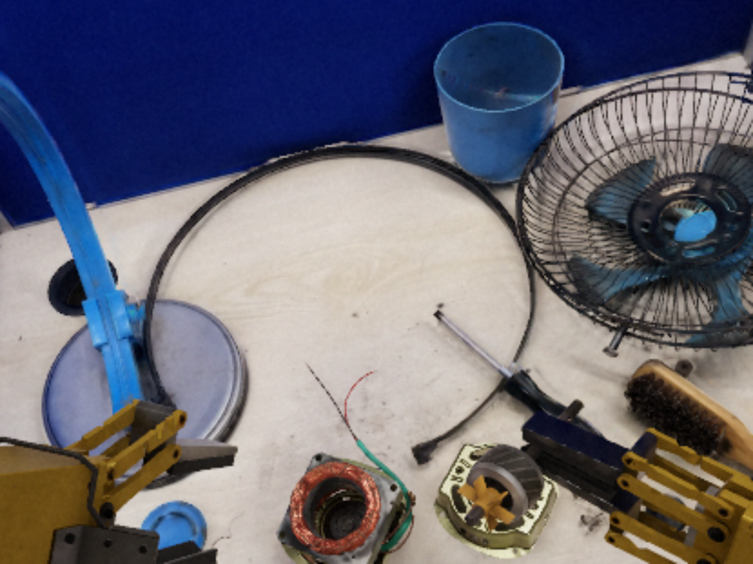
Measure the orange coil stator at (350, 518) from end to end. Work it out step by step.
Real span ≈ 7.9 cm
Opposite edges: (292, 494), (388, 534)
Span in pixels = √((388 - 292)² + (534 - 494)²) = 104 px
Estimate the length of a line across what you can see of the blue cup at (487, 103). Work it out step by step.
Real span ≈ 10.7 cm
Opposite edges: (442, 112), (560, 89)
Span in pixels = √((560 - 442)² + (112 - 89)²) = 120 px
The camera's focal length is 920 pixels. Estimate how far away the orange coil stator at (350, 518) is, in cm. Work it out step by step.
Distance from the camera = focal length · real span / span in pixels = 920 · 7.9 / 104 = 69.9 cm
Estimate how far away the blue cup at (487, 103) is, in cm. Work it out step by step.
Distance from the camera = focal length · real span / span in pixels = 920 · 10.7 / 120 = 82.0 cm
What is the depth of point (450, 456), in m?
0.79
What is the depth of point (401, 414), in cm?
81.5
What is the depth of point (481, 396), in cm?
81.1
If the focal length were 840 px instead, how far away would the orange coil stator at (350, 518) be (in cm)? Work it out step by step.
Distance from the camera = focal length · real span / span in pixels = 840 · 7.9 / 104 = 63.8 cm
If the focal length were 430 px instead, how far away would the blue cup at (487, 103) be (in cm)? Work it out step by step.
Distance from the camera = focal length · real span / span in pixels = 430 · 10.7 / 120 = 38.3 cm
